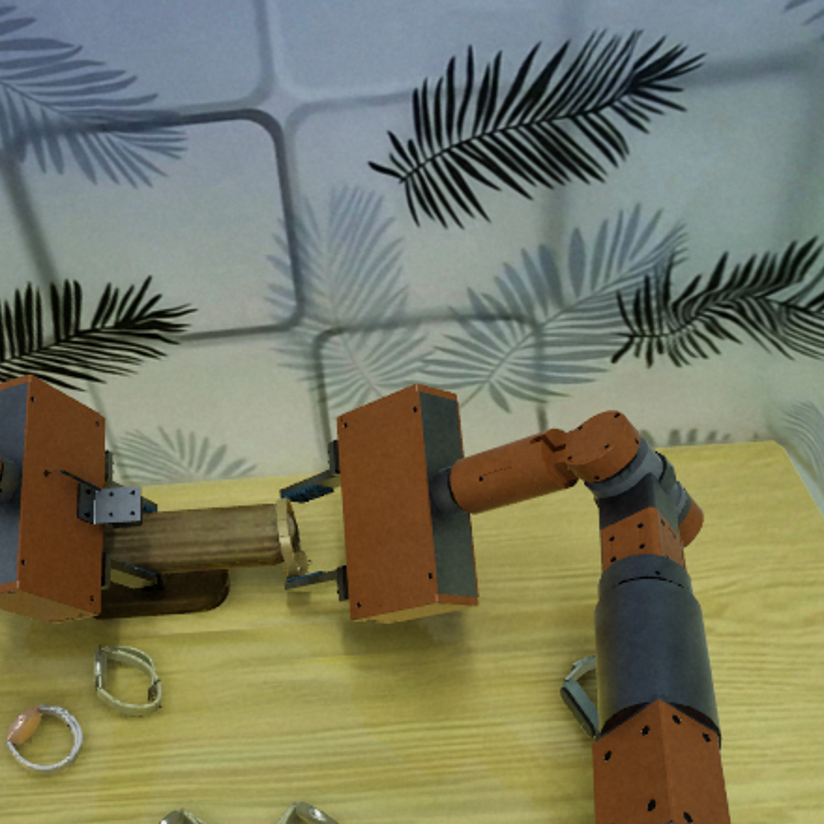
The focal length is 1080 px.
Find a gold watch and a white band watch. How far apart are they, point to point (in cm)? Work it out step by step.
Gold watch: at (293, 566), depth: about 85.4 cm
White band watch: at (27, 725), depth: about 81.8 cm
Offset in the image plane: about 23.3 cm
Depth offset = 85.4 - 81.8 = 3.6 cm
Distance = sqrt(offset in the image plane^2 + depth offset^2) = sqrt(23.3^2 + 3.6^2) = 23.6 cm
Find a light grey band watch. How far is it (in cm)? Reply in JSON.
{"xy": [579, 701], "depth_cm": 79.4}
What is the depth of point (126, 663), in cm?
87.4
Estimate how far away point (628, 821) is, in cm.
47.7
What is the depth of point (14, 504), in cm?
72.7
